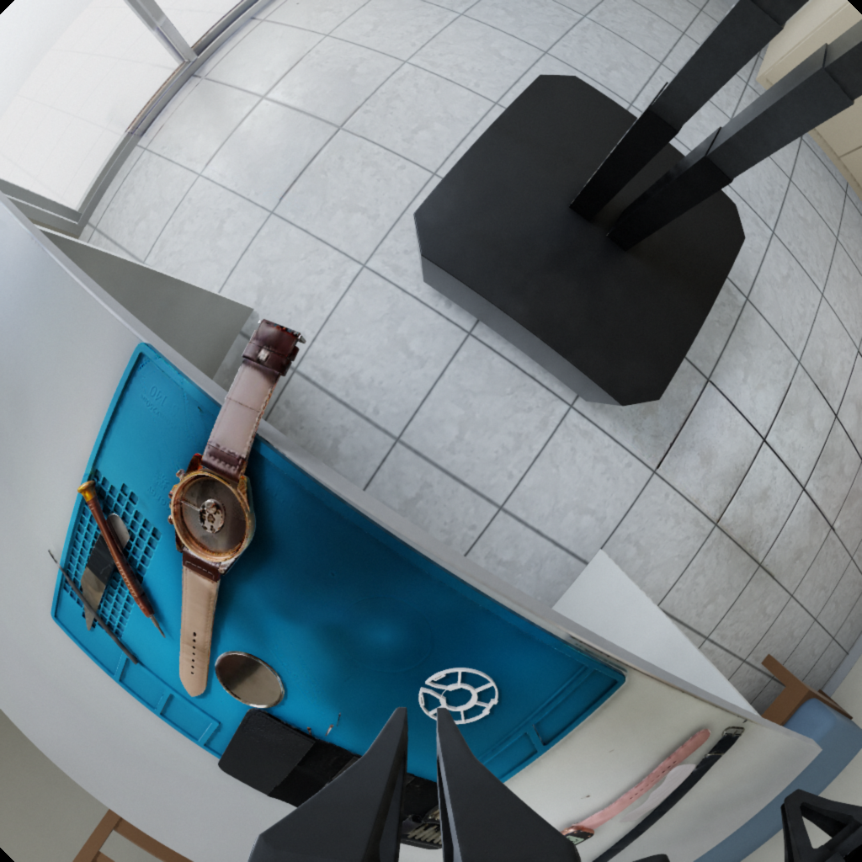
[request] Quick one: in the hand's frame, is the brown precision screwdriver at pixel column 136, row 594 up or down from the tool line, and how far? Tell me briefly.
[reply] The gripper should go 0.6 inches down.
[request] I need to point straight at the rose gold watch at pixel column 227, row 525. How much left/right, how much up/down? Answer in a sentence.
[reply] To point right at the rose gold watch at pixel column 227, row 525, I need to shift 4.0 inches left and 1.4 inches up.
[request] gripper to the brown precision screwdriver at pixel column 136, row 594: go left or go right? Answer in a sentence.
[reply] Relative to the gripper, the brown precision screwdriver at pixel column 136, row 594 is on the left.
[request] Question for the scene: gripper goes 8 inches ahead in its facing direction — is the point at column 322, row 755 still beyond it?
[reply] Nope.
